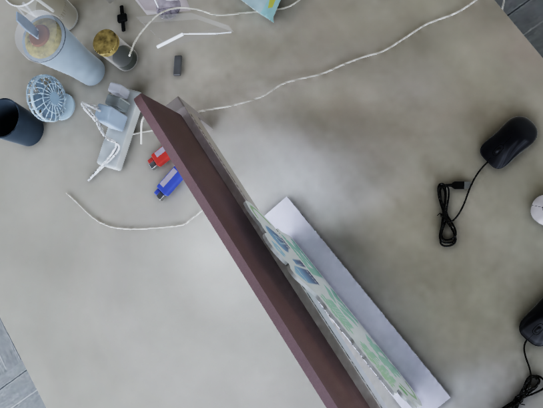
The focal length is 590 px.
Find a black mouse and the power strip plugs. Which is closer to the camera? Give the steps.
Black mouse: at (491, 151), depth ≈ 105.7 cm
Power strip plugs: at (115, 114), depth ≈ 118.7 cm
Comparison: 105.7 < 118.7
Answer: black mouse
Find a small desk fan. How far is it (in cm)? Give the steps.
Pixel: (56, 104)
Opposite edges: (32, 113), (63, 87)
Size in pixels = √((63 - 32)² + (113 - 87)²) = 40 px
Physical size ≈ 9.0 cm
Depth = focal length × physical size / size in pixels = 590 × 9.0 / 40 = 132.8 cm
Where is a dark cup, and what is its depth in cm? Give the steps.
Pixel: (26, 129)
Opposite edges: (6, 140), (22, 106)
Size in pixels = √((22 - 6)² + (140 - 106)²) = 38 px
Physical size ≈ 7.9 cm
Depth = focal length × physical size / size in pixels = 590 × 7.9 / 38 = 122.7 cm
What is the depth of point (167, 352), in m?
1.183
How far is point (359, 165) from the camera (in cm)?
113.2
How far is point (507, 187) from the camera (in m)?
1.066
